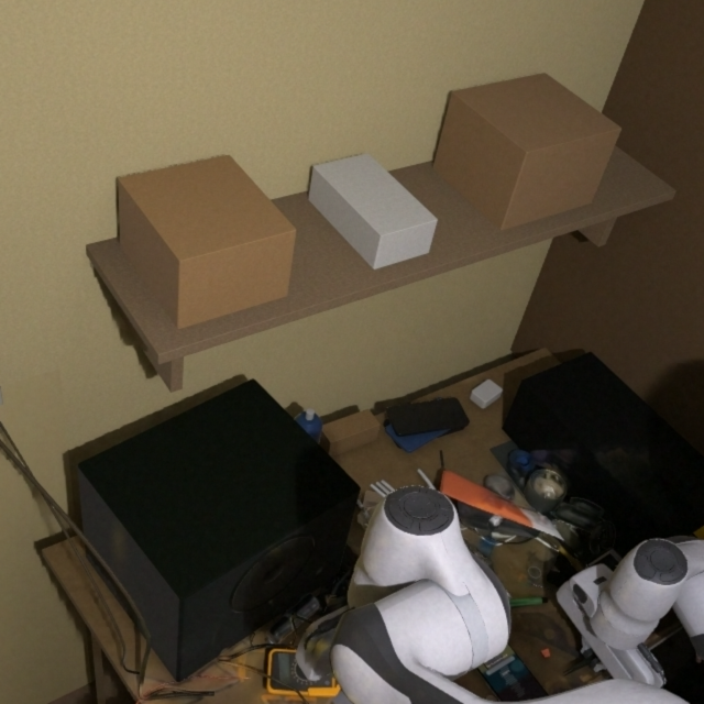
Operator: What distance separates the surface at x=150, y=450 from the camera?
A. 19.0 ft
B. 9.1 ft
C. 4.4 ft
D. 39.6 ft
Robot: C.
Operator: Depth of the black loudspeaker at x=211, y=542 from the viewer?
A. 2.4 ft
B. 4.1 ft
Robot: B.
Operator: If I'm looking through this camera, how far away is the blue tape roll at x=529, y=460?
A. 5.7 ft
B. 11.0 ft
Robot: A.
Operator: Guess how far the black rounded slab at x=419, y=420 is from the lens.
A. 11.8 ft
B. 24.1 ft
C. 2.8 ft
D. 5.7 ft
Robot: D.
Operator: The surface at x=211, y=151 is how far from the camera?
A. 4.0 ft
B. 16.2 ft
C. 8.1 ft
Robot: A.
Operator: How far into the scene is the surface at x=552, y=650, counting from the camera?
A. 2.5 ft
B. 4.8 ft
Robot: B.
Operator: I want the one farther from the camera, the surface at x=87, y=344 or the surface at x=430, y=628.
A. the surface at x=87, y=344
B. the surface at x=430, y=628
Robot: A.
